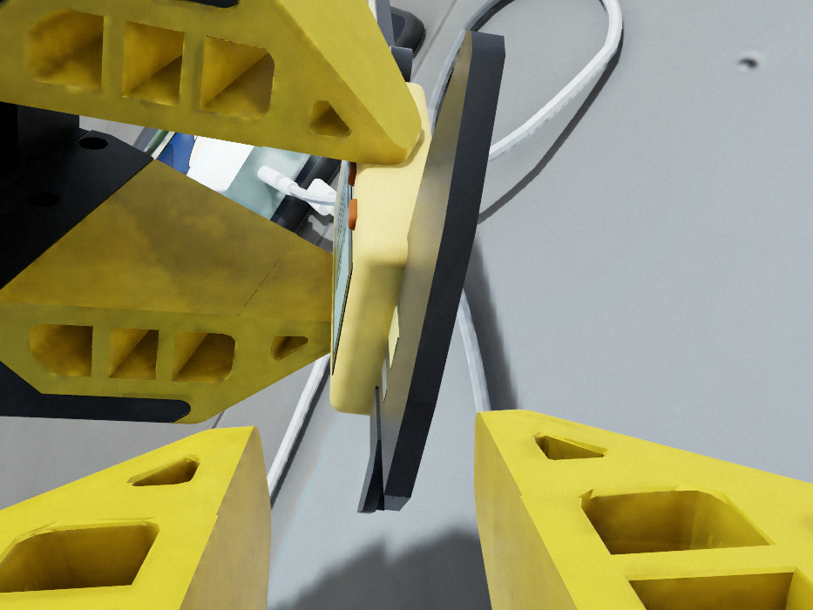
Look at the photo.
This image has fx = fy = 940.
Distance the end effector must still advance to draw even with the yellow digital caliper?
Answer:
4.2 centimetres
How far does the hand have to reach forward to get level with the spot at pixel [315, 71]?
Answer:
5.7 centimetres
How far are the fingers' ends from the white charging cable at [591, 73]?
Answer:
21.9 centimetres
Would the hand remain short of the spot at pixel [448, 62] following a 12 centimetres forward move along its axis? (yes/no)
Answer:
yes
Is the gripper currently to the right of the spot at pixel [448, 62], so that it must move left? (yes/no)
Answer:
no
